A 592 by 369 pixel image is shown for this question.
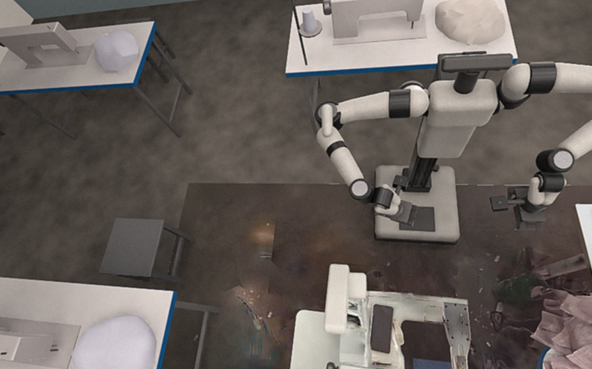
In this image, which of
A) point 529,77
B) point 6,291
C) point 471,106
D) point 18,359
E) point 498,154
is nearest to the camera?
point 529,77

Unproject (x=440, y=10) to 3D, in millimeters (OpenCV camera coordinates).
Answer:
(786, -947, 1802)

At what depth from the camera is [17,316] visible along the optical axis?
162.1 cm

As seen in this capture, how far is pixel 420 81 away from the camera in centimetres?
258.8

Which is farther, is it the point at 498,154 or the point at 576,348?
the point at 498,154

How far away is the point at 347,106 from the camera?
1.051 meters

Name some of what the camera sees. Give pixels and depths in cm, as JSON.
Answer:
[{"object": "black smartphone", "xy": [379, 330], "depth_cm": 126.4}]

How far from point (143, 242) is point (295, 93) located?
5.322 feet

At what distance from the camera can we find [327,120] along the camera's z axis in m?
1.032

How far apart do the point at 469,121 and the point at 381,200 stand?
43.4 centimetres

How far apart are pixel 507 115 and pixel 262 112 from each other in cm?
181.2

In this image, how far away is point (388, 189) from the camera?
3.134 feet

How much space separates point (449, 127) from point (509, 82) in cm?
26.2

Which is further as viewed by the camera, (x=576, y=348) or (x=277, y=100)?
(x=277, y=100)

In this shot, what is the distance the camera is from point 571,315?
1.232m

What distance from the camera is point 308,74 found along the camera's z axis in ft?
6.263

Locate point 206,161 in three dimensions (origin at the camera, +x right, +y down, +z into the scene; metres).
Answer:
(-0.718, -0.190, 2.665)

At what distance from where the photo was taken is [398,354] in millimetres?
1237
